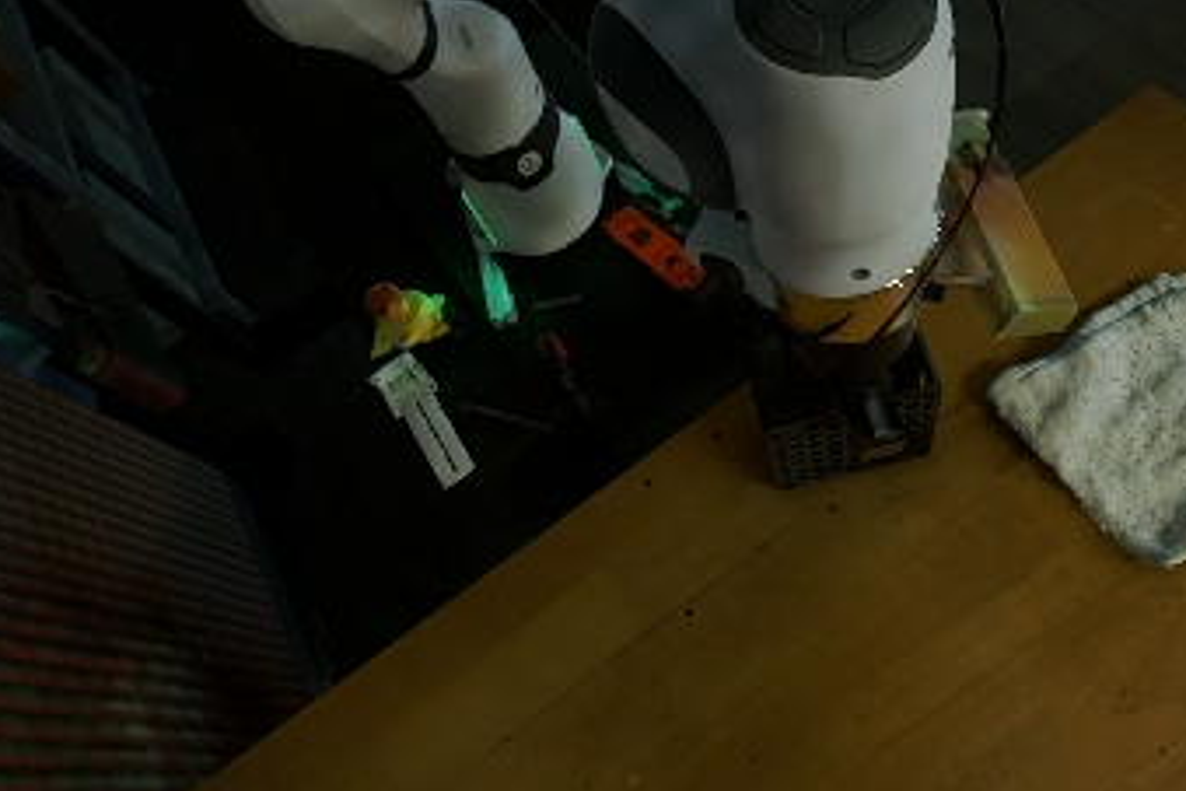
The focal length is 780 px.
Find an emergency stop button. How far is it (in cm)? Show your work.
Location: (386, 302)
Opposite edges: (374, 320), (457, 309)
Apparent size = √((457 − 374)² + (320 − 309)²) = 84 px
Actual size ≈ 9.3 cm
Depth = focal length × actual size / apparent size = 780 × 9.3 / 84 = 86.4 cm
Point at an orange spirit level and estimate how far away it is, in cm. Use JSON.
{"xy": [697, 288], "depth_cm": 83.7}
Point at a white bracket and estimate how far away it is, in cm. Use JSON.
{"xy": [393, 379], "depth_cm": 92.8}
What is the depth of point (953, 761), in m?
0.60
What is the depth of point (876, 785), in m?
0.61
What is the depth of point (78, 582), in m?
1.19
